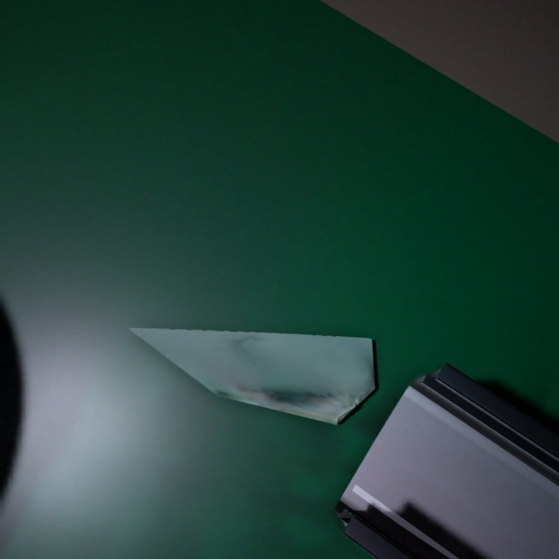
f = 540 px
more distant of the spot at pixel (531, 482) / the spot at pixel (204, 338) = the spot at pixel (204, 338)
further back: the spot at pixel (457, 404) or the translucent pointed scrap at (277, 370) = the translucent pointed scrap at (277, 370)
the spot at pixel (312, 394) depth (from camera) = 8.6 in
